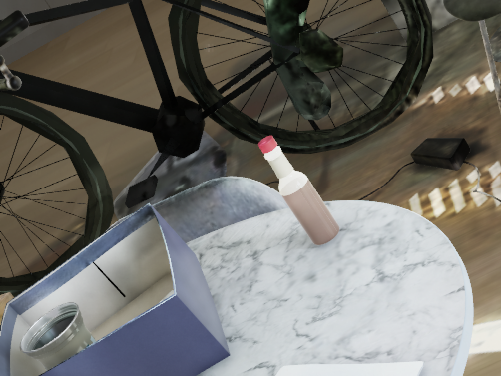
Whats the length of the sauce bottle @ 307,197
approx. 0.16 m

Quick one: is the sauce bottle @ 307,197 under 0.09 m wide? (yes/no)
yes

